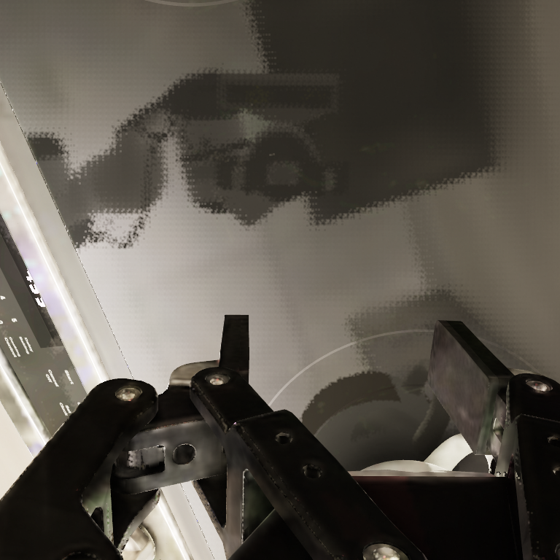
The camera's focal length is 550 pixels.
**What distance is pixel x=219, y=201 from the camera at?**
The depth is 325 mm.

**How close are the fingertips to pixel x=27, y=10, distance-wise?**
Roughly 251 mm.

**Pixel x=219, y=201 right of the gripper?**
No

**Pixel x=215, y=41 is the target. How far do I shift sideways and vertically to align?**
Just 42 mm to the left and 100 mm up.

**Moving forward 200 mm along where it's aimed, does the hand stay short of pixel x=215, y=41?**
No

**How far above or below the gripper's pointing line does pixel x=219, y=201 sit in the in-hand camera?**
You need 12 mm up.

